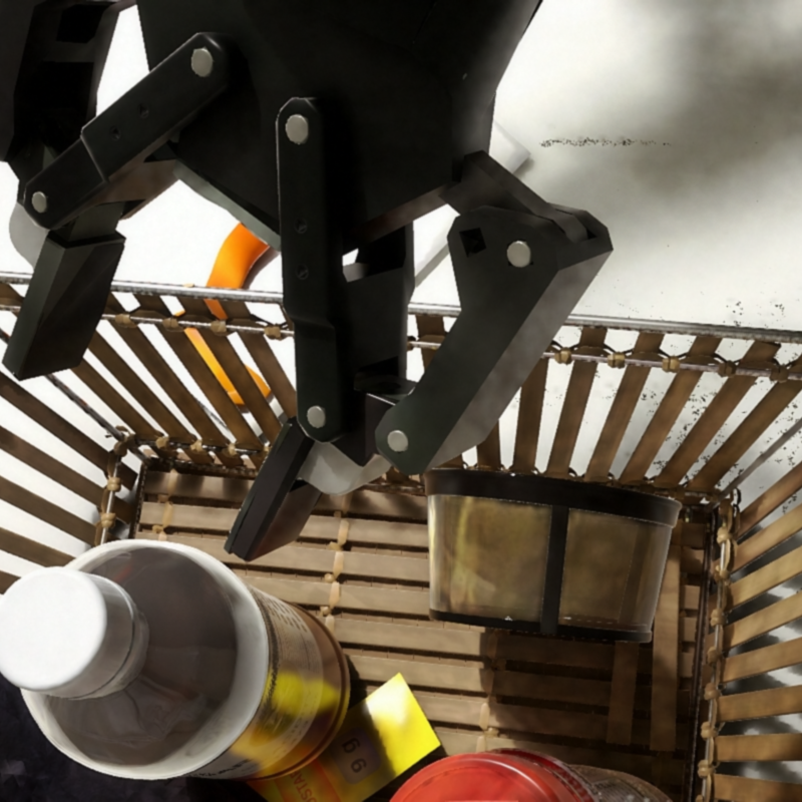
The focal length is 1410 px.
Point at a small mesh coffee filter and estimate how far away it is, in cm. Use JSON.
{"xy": [582, 567], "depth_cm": 45.1}
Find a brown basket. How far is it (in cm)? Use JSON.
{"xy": [343, 583], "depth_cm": 53.9}
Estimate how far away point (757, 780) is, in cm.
46.7
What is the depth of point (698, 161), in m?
0.576
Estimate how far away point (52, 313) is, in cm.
31.9
